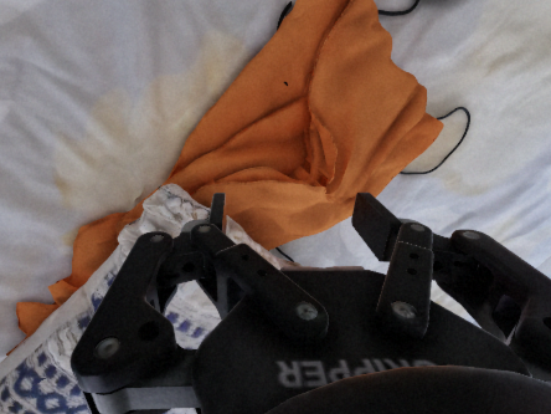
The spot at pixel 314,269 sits 10.2cm from the camera.
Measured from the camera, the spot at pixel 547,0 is 46.3cm away.
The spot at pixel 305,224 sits 40.6cm from the camera.
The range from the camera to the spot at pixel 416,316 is 7.7cm.
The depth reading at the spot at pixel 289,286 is 8.2cm.
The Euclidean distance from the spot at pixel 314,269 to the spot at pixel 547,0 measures 62.4cm.
